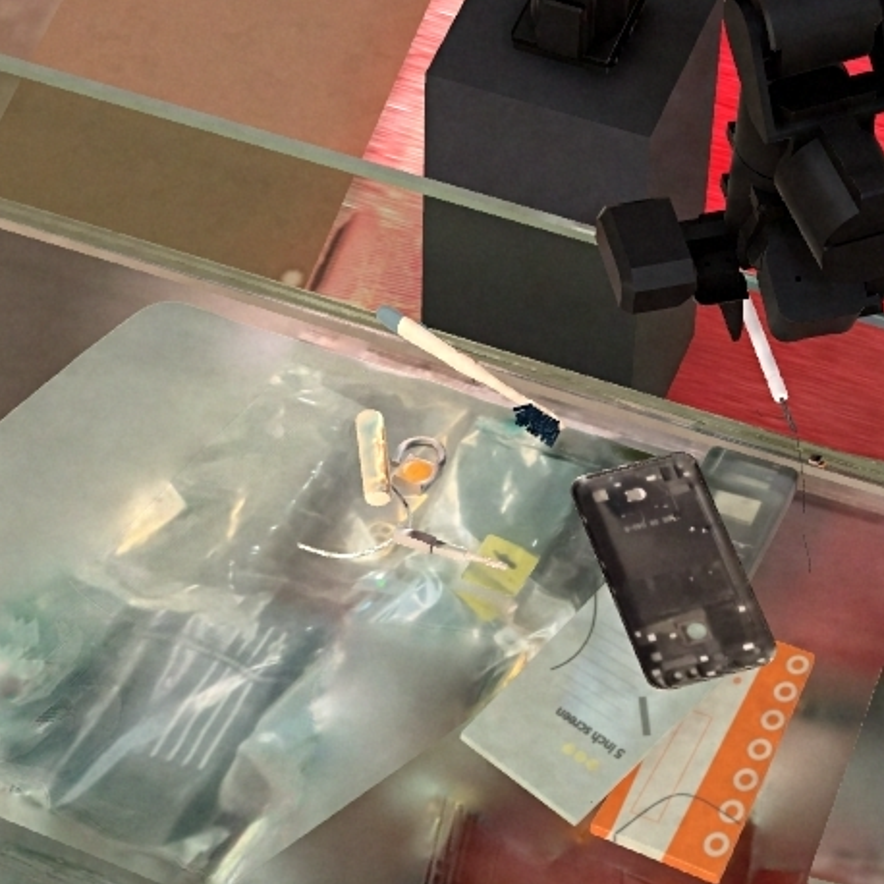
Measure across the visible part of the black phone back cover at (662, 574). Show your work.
Real size: about 7.3 cm
Opposite edges: (612, 595), (733, 546)
Apparent size = sqrt((733 - 612)^2 + (595 - 546)^2) = 131 px
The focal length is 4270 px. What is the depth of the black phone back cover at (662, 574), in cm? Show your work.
Depth = focal length * real size / apparent size = 4270 * 7.3 / 131 = 237.9 cm
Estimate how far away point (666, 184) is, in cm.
257.1
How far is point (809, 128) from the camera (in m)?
2.155
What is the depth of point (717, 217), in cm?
229.2
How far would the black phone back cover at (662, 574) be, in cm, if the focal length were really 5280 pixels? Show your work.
Depth = focal length * real size / apparent size = 5280 * 7.3 / 131 = 294.2 cm
